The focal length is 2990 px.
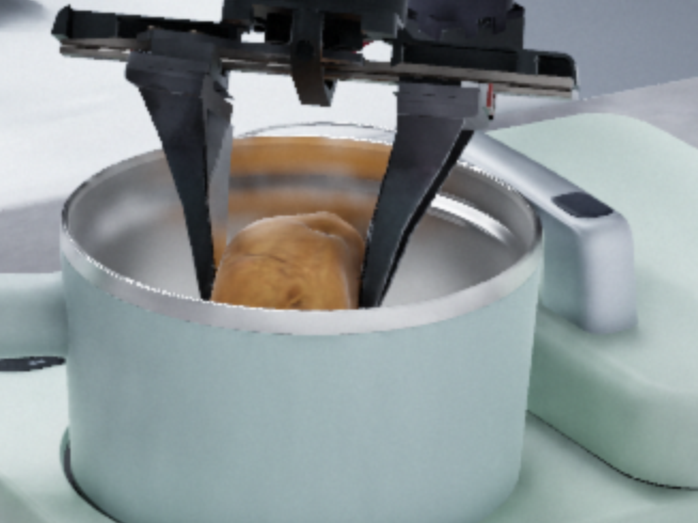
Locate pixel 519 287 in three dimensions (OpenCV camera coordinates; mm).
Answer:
(54, 8, 950)

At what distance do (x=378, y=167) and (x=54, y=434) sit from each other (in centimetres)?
14.7

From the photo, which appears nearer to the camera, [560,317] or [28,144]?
[560,317]

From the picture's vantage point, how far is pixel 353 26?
97.8 cm

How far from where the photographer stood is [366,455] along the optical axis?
36.66 inches

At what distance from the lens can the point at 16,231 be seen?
1.34 metres

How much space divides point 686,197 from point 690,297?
0.10 meters

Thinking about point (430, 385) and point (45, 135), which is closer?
point (430, 385)

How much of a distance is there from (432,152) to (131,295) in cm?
11.2

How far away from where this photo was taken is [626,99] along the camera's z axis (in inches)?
60.17

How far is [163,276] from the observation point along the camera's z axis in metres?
1.04

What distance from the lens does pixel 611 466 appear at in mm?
1010

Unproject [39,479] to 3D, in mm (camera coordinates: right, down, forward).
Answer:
(-102, 72, 989)

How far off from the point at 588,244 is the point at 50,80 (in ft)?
1.77

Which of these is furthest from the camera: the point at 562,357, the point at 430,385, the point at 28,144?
the point at 28,144

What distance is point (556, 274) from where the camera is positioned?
3.416 feet

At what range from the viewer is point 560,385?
1028mm

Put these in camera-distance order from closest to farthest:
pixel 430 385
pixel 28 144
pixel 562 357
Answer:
pixel 430 385
pixel 562 357
pixel 28 144

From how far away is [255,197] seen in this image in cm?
105.2

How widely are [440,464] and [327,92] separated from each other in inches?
5.25

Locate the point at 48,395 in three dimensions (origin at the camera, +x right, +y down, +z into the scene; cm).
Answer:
(-10.6, 4.7, 104.8)

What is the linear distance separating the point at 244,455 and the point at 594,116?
35.5 cm
